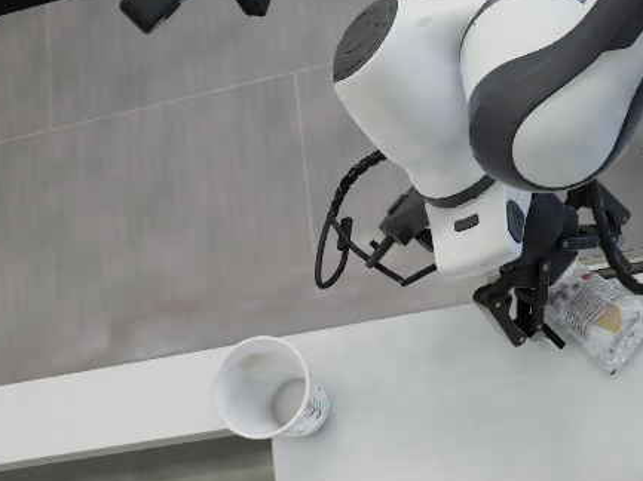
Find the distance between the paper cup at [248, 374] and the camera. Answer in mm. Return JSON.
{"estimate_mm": 855}
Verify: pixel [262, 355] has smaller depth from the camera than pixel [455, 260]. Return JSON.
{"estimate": false}
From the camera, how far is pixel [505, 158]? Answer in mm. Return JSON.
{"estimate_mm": 549}
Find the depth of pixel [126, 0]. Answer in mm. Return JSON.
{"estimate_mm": 685}
